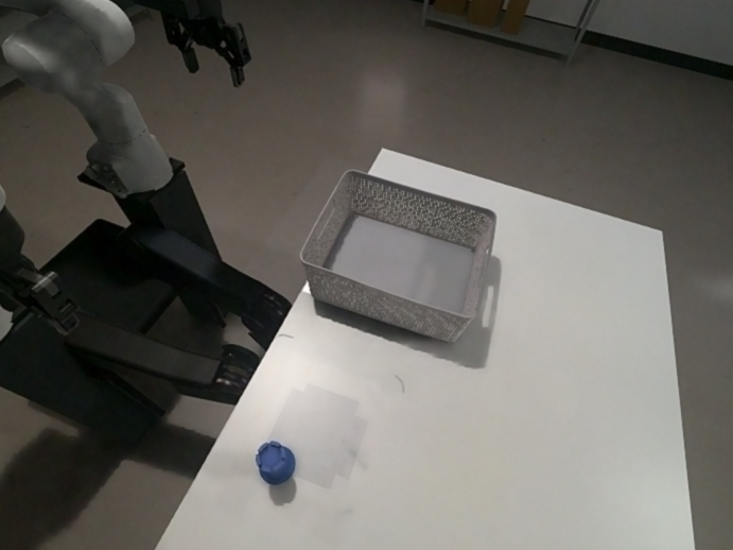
### I want to know how far the grey container seen at <380, 261> is from the camera. Report lengths in centimeters. Answer in JSON.
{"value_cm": 86.5}

### I want to know how far the grey container seen at <380, 261> is from the surface at <119, 137>. Report lengths in centimeters. Answer in JSON.
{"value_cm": 66.6}

### Check whether the surface at <303, 433> lies at a greater depth than the surface at <119, 137>. Answer in JSON.
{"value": false}

